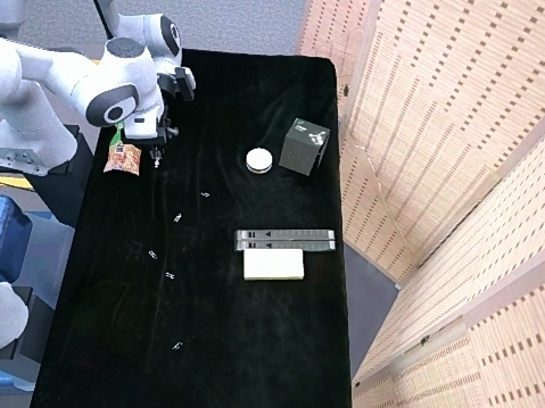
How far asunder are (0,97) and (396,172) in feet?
3.688

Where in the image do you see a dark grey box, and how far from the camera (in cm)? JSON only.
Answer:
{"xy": [294, 153], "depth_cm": 129.1}

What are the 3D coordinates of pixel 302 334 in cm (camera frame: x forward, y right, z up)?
(111.6, 7.4, -32.2)

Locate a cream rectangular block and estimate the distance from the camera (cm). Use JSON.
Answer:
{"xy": [272, 266], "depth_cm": 118.2}

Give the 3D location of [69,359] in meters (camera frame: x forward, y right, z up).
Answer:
(1.066, -0.461, -0.357)

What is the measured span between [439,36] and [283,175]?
0.553 meters

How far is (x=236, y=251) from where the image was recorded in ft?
3.993

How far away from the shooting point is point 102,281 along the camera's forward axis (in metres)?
1.164

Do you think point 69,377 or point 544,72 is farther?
point 69,377

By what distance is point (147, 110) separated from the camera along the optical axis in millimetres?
990

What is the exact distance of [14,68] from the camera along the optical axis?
0.710 meters

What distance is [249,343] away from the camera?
1100mm

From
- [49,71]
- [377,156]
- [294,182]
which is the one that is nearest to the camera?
[49,71]

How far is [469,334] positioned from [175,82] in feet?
3.195

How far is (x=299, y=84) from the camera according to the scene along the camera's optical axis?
1.538 metres

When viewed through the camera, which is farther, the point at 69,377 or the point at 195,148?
the point at 195,148

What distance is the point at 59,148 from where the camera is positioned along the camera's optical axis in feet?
4.238

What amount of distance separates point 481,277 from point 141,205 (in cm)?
88.0

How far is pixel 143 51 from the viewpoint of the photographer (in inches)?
35.39
